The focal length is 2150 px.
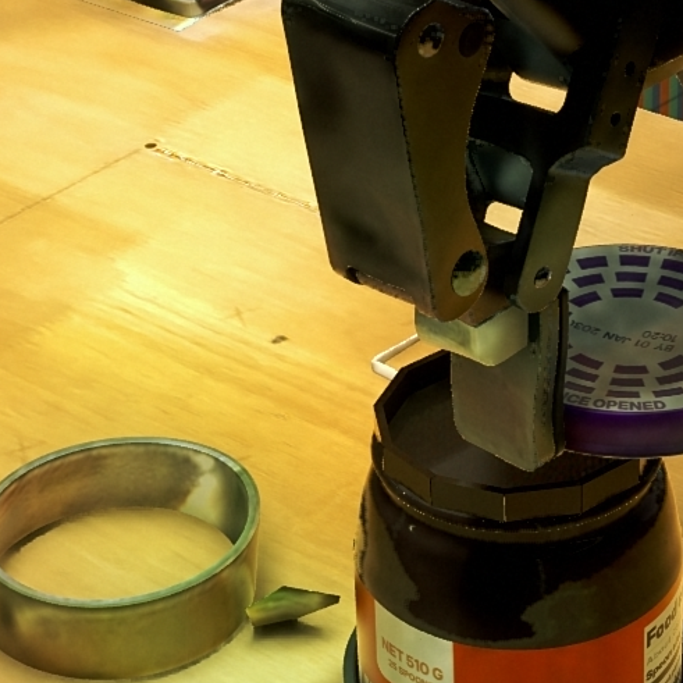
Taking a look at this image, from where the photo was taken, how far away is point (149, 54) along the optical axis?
0.94 metres

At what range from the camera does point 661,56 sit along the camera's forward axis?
1.224 feet

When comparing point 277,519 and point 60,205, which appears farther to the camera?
point 60,205

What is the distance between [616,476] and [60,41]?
0.58 metres

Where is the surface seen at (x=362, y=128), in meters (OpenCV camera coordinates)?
(0.003, -0.034, 0.343)

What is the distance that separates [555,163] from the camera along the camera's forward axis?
1.192 ft

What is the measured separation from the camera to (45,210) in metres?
0.82

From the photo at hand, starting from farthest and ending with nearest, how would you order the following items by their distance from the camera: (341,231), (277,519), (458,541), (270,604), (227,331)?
(227,331)
(277,519)
(270,604)
(458,541)
(341,231)

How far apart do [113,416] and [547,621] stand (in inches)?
11.42

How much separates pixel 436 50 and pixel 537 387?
0.08 m

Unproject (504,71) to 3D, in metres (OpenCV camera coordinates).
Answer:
(0.029, -0.048, 0.383)

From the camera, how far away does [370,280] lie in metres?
0.37

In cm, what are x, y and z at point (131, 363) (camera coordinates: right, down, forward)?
(-7.1, 0.8, 72.4)

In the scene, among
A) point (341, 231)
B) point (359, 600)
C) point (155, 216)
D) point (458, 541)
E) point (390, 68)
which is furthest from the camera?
point (155, 216)

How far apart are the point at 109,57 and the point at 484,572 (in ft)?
1.82

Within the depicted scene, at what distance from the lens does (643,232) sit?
0.78 m

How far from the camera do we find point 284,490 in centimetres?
65.7

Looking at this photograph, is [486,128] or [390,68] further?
[486,128]

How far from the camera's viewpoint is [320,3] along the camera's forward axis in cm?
33.7

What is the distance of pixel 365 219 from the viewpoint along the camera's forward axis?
0.36 meters

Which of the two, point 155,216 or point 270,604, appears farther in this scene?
point 155,216

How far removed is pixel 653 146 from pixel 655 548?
41.9cm

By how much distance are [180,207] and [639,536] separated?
0.41 meters
